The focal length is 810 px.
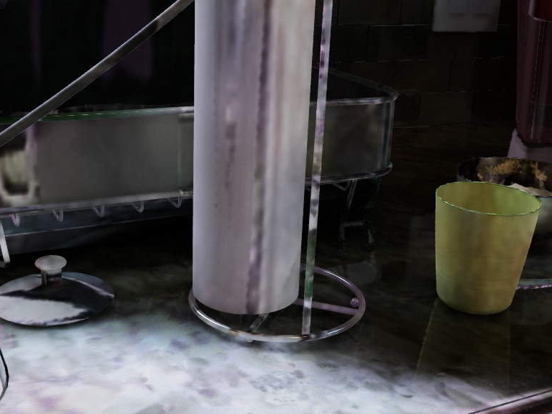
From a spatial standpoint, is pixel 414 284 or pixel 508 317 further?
pixel 414 284

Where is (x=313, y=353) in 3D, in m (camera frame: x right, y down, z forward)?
(0.025, 0.097, 0.533)

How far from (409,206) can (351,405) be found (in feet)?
1.244

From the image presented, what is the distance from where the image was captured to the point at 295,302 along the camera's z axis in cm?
58.7

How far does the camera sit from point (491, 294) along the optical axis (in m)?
0.584

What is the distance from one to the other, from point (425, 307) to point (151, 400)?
0.757ft

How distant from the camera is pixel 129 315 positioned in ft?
1.878

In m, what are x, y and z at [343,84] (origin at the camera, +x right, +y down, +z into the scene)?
(0.070, -0.127, 0.832)

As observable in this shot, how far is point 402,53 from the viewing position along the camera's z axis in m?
1.111

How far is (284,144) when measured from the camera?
52.7 cm

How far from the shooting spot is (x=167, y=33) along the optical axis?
2.756 ft

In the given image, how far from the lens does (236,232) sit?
0.540m

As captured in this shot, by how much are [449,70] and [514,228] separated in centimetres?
63.9

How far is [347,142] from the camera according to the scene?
0.708 meters

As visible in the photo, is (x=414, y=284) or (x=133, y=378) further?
(x=414, y=284)

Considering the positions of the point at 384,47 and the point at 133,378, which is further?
the point at 384,47

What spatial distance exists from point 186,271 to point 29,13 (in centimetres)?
33.0
